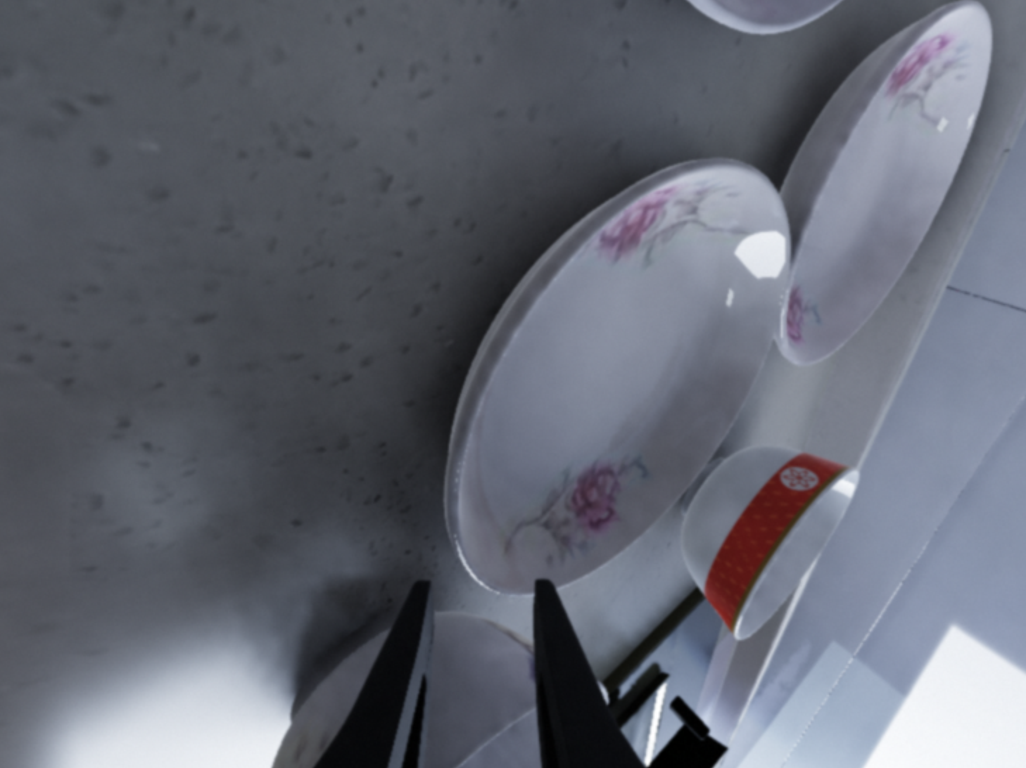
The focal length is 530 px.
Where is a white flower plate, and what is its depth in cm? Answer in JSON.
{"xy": [527, 474], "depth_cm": 18.0}
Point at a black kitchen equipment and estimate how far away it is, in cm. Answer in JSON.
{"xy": [700, 756], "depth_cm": 37.3}
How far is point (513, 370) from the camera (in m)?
0.152
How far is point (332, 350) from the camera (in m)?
0.122
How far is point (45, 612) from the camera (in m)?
0.107
